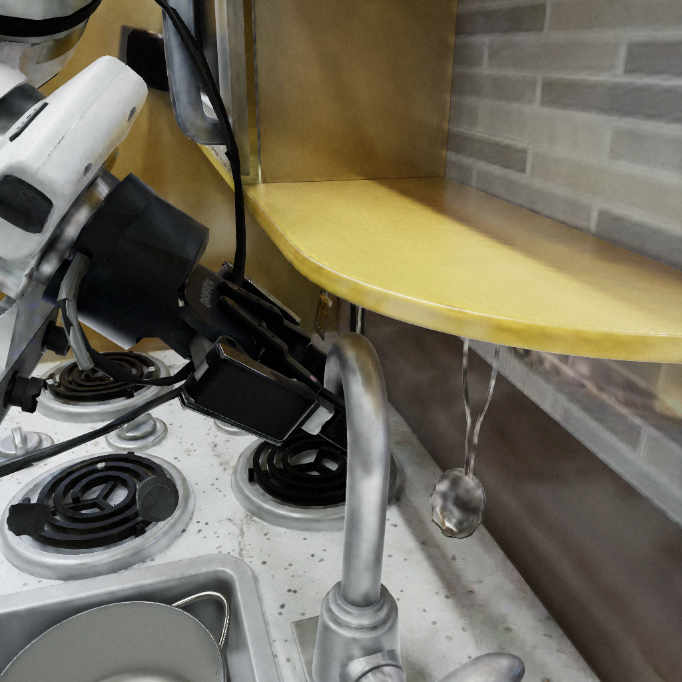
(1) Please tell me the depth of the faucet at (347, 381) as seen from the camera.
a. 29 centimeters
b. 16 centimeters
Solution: a. 29 centimeters
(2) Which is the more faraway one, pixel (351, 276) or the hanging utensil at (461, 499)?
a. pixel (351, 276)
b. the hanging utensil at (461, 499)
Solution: b. the hanging utensil at (461, 499)
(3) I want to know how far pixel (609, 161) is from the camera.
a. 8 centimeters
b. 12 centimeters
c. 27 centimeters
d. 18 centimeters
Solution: c. 27 centimeters
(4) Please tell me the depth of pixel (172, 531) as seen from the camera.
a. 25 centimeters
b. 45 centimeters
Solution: b. 45 centimeters
